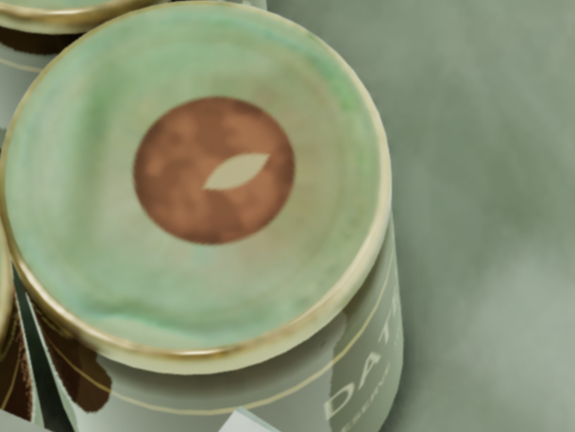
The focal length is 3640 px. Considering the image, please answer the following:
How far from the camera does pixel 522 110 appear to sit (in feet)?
1.704

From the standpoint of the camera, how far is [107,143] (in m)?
0.451

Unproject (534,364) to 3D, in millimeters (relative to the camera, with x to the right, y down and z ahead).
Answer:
(34, 21, 504)

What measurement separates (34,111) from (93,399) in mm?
40

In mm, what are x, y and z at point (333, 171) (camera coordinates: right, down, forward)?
(6, -5, 447)

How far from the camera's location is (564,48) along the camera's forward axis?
0.522 m

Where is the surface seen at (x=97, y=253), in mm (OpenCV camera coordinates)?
(-23, 5, 445)

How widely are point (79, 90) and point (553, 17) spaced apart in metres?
0.096

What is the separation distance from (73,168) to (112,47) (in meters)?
0.017

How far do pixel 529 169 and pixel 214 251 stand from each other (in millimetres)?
84

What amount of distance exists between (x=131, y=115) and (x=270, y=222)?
23mm

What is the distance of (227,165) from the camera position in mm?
448

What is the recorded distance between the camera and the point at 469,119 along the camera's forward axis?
52.0cm

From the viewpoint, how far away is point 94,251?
0.445 metres

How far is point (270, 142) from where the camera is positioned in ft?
1.474

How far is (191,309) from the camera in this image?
0.441m

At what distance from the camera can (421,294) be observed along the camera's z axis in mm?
510
